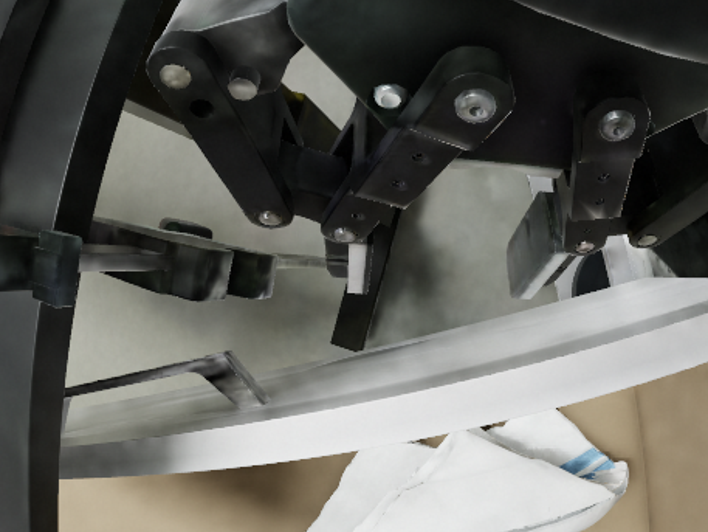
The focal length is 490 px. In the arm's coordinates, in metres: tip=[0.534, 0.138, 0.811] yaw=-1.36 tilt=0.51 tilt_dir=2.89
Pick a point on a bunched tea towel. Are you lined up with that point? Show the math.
Bunched tea towel: pixel (406, 518)
Where the gripper would land: (464, 274)
Gap right in the image ≈ -0.016 m
Gap up in the image ≈ -0.150 m
Image right, in the arm's axes = (cos(yaw), sin(yaw)) = (cos(-1.36), sin(-1.36)) = (0.209, -0.978)
Image up, in the arm's axes = (-sin(yaw), cos(yaw)) = (0.978, 0.209)
Move = gap right × image right + gap up × image up = -0.016 × (0.209, -0.978) + (-0.150) × (0.978, 0.209) = (-0.150, -0.016) m
Target = tip + move = (0.534, 0.138) + (-0.150, -0.016) = (0.384, 0.122) m
Length of the move = √((-0.150)² + (-0.016)²) = 0.151 m
Lined up (within 0.02 m)? 0.151 ≥ 0.02, so no
